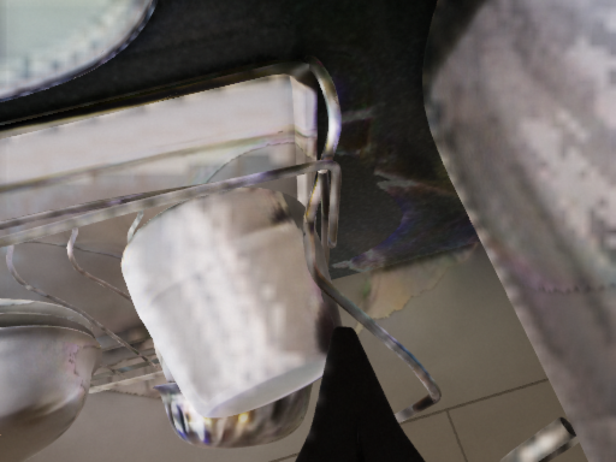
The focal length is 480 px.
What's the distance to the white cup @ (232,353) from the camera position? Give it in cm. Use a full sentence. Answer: The white cup @ (232,353) has a depth from the camera of 23.2 cm.
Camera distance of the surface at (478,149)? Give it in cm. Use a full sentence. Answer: Relative to the camera, the surface at (478,149) sits at a depth of 21.1 cm.
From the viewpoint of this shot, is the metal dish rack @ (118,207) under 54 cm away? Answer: Yes.
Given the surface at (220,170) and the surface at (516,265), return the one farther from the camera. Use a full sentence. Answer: Of the surface at (220,170) and the surface at (516,265), the more distant from the viewpoint is the surface at (220,170).
